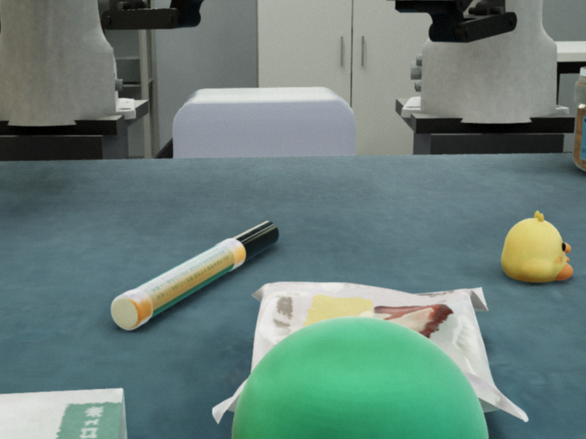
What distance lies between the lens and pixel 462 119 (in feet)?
3.016

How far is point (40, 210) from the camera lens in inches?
22.56

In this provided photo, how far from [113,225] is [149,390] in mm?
245

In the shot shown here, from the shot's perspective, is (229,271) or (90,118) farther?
(90,118)

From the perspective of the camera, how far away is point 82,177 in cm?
68.3

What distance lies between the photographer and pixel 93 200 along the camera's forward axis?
0.603m

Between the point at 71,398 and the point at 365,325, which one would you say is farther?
the point at 71,398

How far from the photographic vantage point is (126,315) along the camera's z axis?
0.358m

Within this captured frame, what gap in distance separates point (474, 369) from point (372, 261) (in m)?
0.195

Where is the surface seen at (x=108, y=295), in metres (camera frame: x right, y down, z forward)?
(-0.090, 0.037, 0.404)

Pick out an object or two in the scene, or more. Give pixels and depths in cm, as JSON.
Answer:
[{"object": "green ball", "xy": [316, 422], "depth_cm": 18.4}, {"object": "duck", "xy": [539, 254], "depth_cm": 41.9}]

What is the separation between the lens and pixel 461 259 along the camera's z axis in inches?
18.28

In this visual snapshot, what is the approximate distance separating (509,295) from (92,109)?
2.116 feet

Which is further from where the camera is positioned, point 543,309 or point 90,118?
point 90,118

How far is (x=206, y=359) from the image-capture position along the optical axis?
331 mm

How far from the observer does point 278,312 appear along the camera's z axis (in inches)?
12.02

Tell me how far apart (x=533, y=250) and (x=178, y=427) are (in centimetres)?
21.7

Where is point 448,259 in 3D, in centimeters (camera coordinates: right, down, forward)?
(8.4, 2.2, 46.3)
